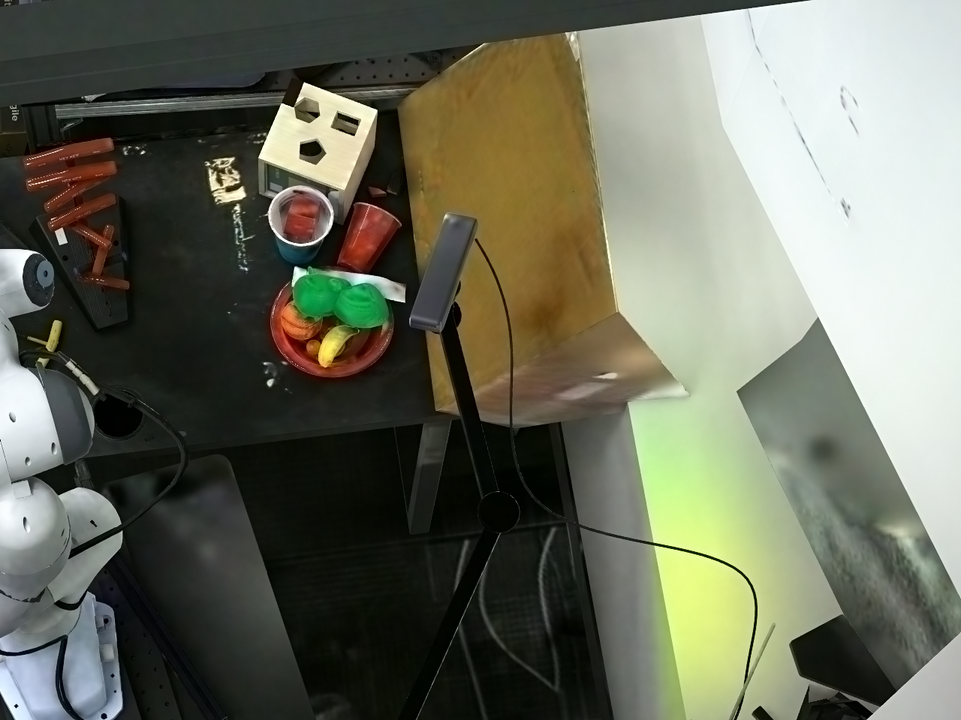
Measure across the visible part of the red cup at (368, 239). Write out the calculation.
Physical size ≈ 6.3 cm
Edges: (346, 233), (386, 244)
Size in the image = sqrt((386 - 346)^2 + (244 - 233)^2) = 41 px
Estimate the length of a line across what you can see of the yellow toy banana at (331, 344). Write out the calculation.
Physical size ≈ 6.8 cm
Edges: (318, 360), (348, 326)
Size in the image = sqrt((348 - 318)^2 + (360 - 326)^2) = 45 px
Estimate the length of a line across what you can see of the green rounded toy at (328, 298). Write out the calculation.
Physical size ≈ 14.7 cm
Edges: (293, 288), (388, 315)
Size in the image = sqrt((388 - 293)^2 + (315 - 288)^2) = 99 px
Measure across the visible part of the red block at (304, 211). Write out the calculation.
Physical size ≈ 6.2 cm
Edges: (296, 236), (310, 197)
Size in the image = sqrt((310 - 296)^2 + (236 - 197)^2) = 41 px
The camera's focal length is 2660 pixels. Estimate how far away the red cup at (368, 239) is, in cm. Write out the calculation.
Depth = focal length * physical size / size in the image = 2660 * 6.3 / 41 = 408.7 cm
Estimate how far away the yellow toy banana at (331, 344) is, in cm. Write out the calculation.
Depth = focal length * physical size / size in the image = 2660 * 6.8 / 45 = 402.0 cm
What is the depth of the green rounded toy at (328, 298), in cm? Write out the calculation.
Depth = focal length * physical size / size in the image = 2660 * 14.7 / 99 = 395.0 cm
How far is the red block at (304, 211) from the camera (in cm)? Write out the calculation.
Depth = focal length * physical size / size in the image = 2660 * 6.2 / 41 = 402.2 cm
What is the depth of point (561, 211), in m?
3.819
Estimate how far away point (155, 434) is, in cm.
397.5
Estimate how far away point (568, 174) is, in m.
3.818
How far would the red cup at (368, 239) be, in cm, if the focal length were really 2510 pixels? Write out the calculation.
Depth = focal length * physical size / size in the image = 2510 * 6.3 / 41 = 385.7 cm
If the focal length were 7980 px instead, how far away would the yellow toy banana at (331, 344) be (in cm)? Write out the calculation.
Depth = focal length * physical size / size in the image = 7980 * 6.8 / 45 = 1205.9 cm
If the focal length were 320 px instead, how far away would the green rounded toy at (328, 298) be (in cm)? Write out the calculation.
Depth = focal length * physical size / size in the image = 320 * 14.7 / 99 = 47.5 cm
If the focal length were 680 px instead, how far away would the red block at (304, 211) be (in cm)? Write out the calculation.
Depth = focal length * physical size / size in the image = 680 * 6.2 / 41 = 102.8 cm
